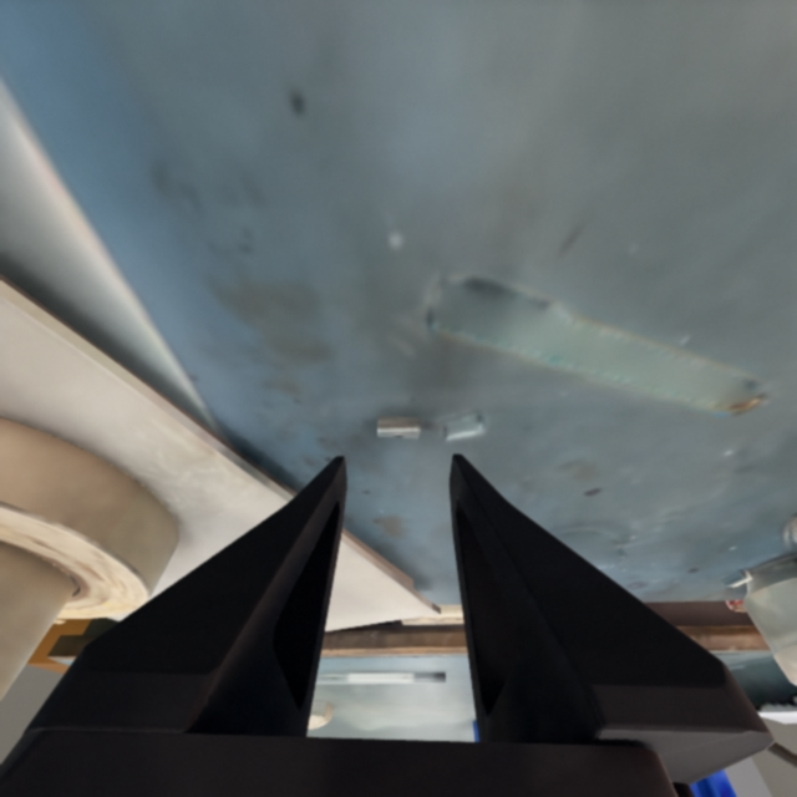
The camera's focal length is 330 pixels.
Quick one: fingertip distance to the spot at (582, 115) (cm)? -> Approx. 10.4 cm
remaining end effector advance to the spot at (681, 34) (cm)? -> Approx. 0.7 cm
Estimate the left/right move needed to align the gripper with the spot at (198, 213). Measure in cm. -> Left: 5.1 cm
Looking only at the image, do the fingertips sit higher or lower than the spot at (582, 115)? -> Lower
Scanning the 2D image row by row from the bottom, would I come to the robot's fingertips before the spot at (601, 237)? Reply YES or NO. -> YES
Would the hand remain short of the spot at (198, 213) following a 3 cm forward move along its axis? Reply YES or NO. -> NO
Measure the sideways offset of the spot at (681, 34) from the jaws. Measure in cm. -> Right: 5.4 cm
